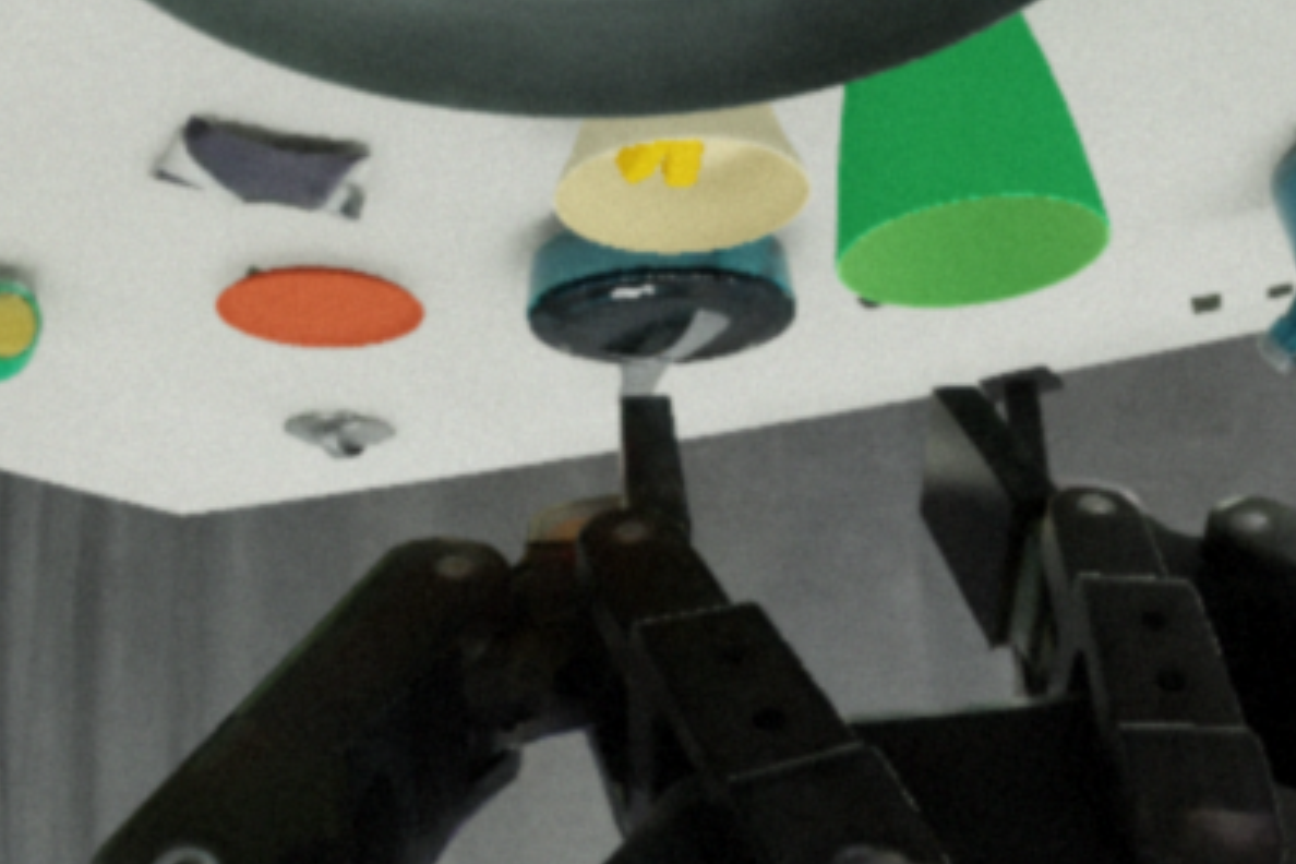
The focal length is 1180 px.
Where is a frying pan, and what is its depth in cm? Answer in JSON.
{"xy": [626, 322], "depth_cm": 47.8}
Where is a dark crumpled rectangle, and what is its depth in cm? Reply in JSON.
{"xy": [319, 188], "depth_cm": 42.6}
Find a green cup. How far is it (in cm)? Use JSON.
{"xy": [986, 224], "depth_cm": 34.7}
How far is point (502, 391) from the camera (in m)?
0.69
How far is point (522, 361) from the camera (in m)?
0.64
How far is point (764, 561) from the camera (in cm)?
117.5
